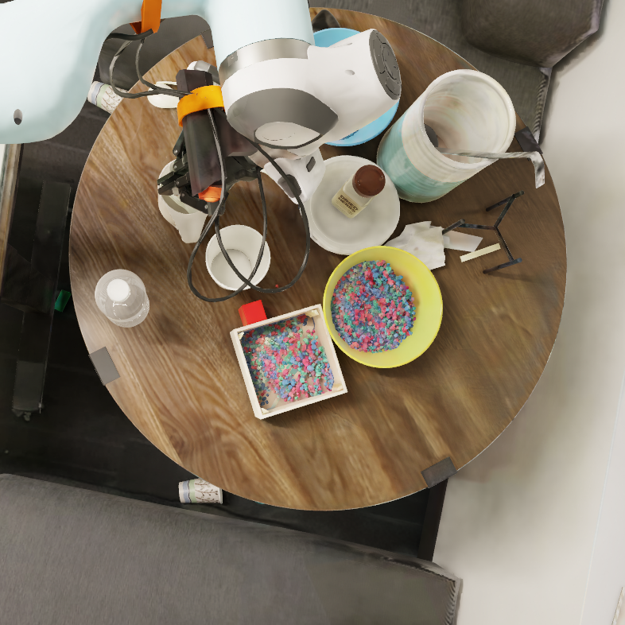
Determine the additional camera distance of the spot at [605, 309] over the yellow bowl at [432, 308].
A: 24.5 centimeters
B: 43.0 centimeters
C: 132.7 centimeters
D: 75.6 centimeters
B
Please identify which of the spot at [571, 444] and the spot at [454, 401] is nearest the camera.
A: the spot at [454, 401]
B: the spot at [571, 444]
A
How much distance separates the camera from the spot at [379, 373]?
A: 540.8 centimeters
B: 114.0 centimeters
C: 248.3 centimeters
B
